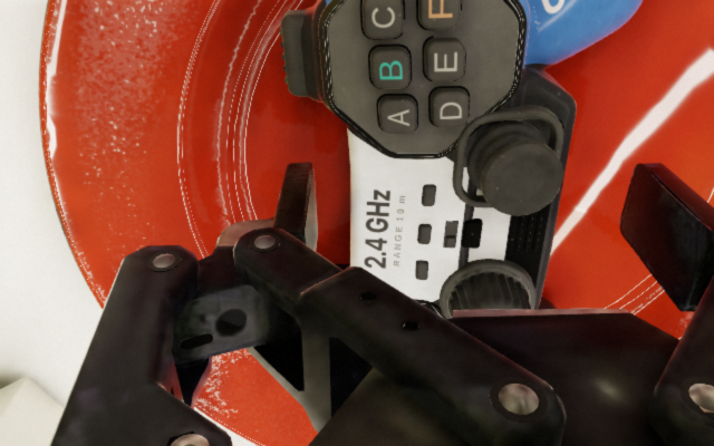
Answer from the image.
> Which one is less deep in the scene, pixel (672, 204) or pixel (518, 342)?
Pixel (518, 342).
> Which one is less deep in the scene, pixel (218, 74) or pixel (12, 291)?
Pixel (218, 74).
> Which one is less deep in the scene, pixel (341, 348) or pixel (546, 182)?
Pixel (341, 348).
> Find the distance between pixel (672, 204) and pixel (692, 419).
7.7 centimeters.
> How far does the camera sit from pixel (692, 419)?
7.0 centimeters.
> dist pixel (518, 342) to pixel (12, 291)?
19.1 centimeters.
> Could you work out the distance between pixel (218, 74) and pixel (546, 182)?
9.4 centimeters.
